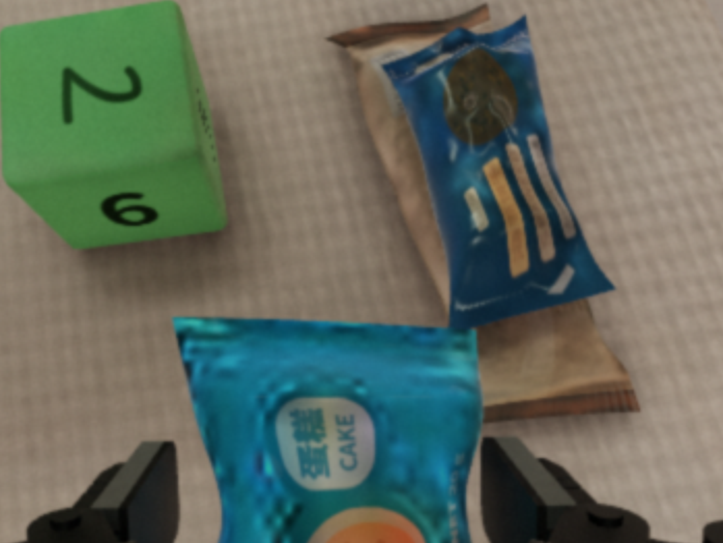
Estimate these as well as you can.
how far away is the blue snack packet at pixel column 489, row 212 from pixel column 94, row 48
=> 158 millimetres
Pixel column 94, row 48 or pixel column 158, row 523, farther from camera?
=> Pixel column 94, row 48
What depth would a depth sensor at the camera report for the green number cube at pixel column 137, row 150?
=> 231 millimetres
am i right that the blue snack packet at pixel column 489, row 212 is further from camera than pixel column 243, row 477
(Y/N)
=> Y
